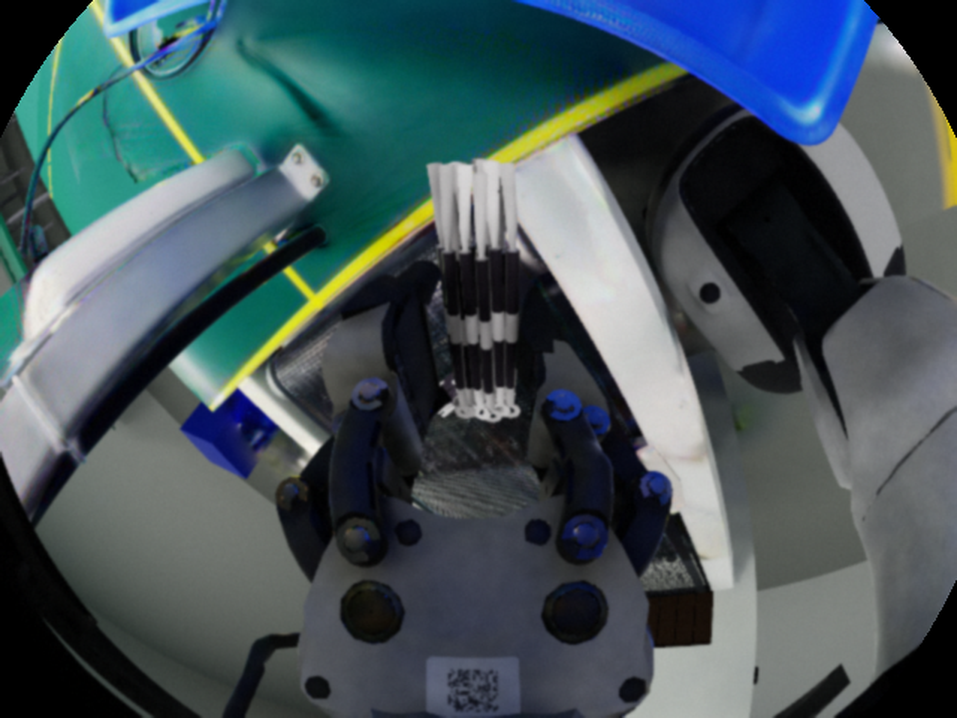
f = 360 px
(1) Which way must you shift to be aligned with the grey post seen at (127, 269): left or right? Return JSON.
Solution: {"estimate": "left"}
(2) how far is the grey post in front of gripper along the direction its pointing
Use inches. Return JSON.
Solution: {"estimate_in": 0.6}
